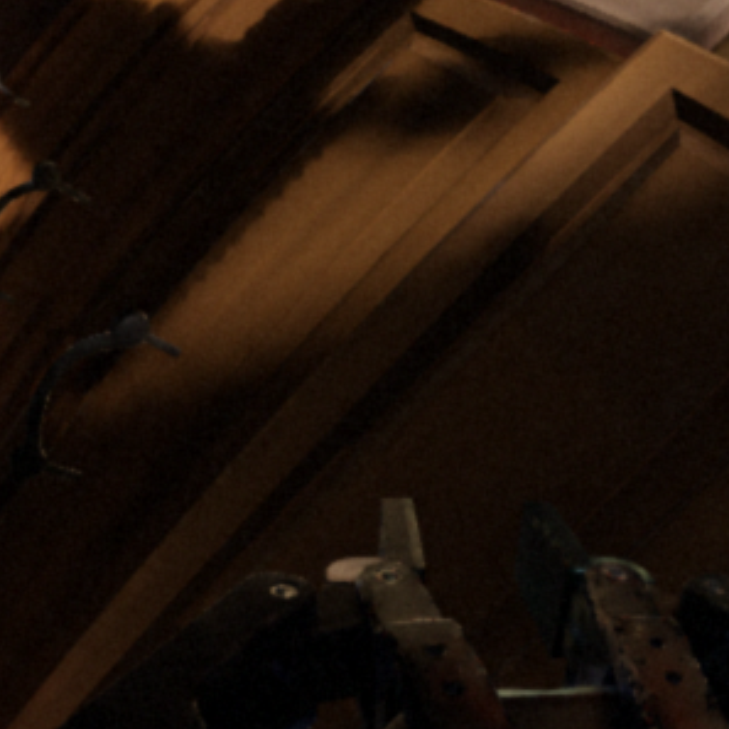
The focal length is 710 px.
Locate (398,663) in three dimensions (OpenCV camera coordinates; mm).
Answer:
(5, 39, 88)

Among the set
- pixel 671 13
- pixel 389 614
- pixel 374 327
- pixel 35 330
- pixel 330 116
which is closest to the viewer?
pixel 389 614

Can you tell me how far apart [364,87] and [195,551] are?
0.740 feet

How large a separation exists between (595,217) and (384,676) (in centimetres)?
15.8

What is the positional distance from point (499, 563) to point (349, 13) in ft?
0.969

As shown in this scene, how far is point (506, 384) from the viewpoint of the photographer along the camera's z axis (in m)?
0.195

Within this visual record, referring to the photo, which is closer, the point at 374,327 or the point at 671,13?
the point at 374,327

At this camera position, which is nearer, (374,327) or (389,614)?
(389,614)

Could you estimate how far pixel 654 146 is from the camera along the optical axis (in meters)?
0.208

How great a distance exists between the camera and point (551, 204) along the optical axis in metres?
0.208

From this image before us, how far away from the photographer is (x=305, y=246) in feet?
0.973

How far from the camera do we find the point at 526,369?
0.636ft

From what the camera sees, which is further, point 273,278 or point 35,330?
point 35,330

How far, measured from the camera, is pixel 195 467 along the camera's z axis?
0.282 m

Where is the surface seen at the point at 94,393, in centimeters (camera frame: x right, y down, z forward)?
(-13.3, 1.2, 33.7)

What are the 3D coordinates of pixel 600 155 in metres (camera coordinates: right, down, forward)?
(0.071, -0.066, 0.206)

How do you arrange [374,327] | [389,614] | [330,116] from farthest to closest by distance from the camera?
1. [330,116]
2. [374,327]
3. [389,614]

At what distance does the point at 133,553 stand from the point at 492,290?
184mm

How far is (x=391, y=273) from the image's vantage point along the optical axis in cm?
26.6

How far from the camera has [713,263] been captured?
0.582 ft

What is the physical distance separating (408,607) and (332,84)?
281 mm

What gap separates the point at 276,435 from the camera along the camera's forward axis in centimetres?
22.8

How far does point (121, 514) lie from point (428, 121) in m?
0.215
